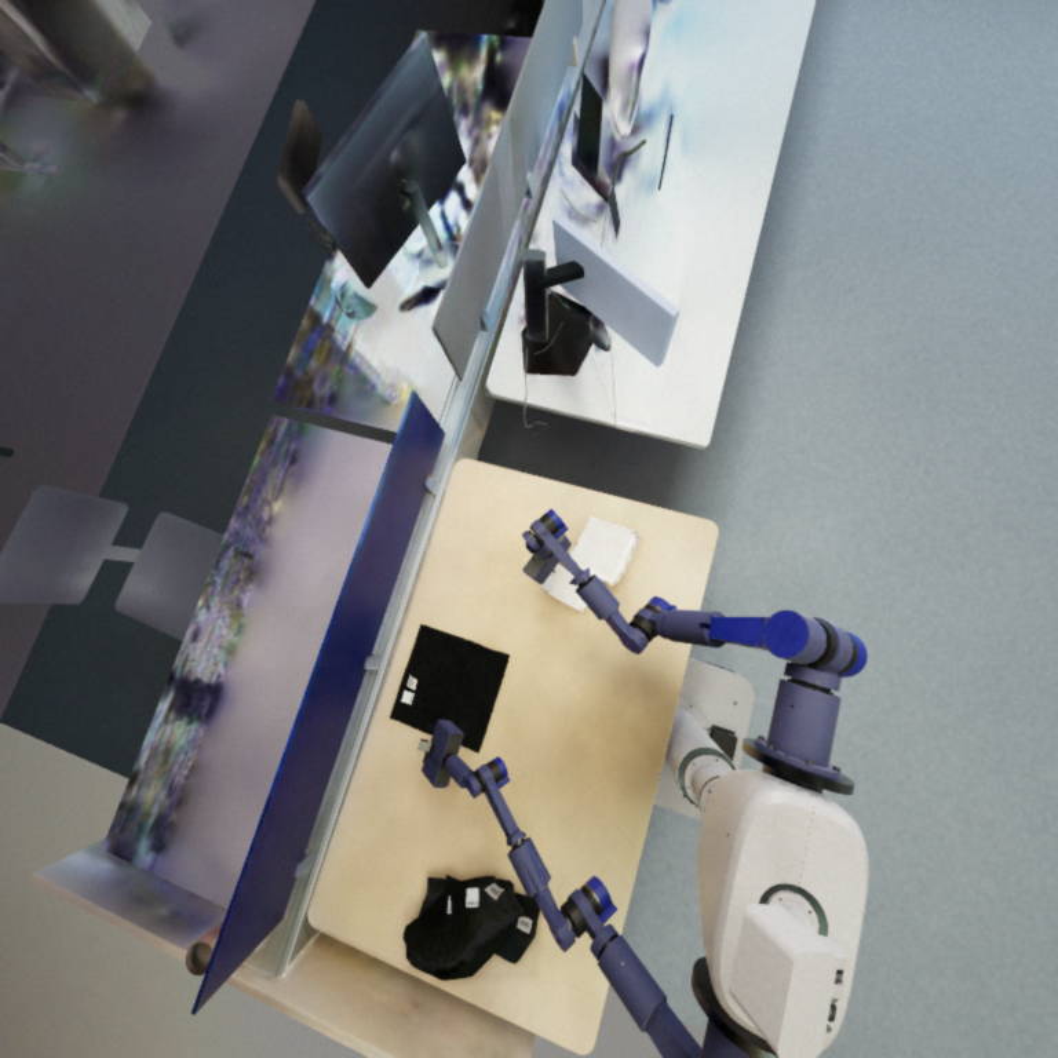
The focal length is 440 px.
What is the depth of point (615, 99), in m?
1.623
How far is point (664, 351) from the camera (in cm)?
122.2
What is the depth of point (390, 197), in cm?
140.8
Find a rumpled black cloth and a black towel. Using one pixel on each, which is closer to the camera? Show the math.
Rumpled black cloth: pixel (515, 948), depth ≈ 123.5 cm
Black towel: pixel (451, 668), depth ≈ 140.4 cm
Compare the depths: 123.5 < 140.4
Answer: rumpled black cloth
